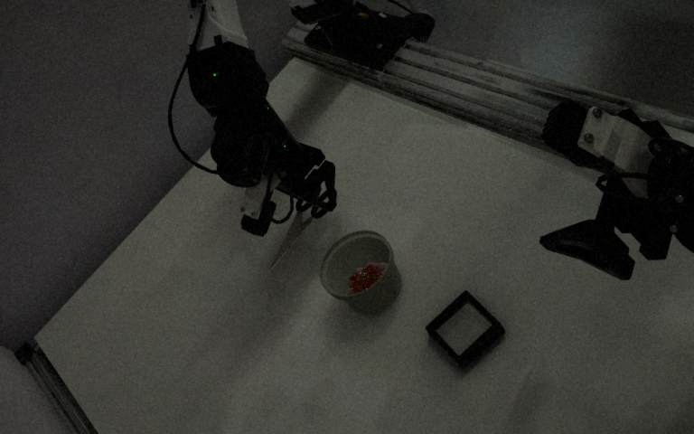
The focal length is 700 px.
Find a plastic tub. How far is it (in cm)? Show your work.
Pixel: (352, 248)
Edges: (328, 249), (400, 289)
Span in the image = sqrt((400 - 328)^2 + (289 - 249)^2) = 82 px
Actual span: about 11.2 cm
Depth = focal length * actual span / span in the image = 700 * 11.2 / 82 = 95.6 cm
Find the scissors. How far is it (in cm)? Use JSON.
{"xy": [293, 231], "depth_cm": 103.4}
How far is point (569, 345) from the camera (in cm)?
80.1
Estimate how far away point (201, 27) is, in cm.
86.3
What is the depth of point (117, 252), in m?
1.268
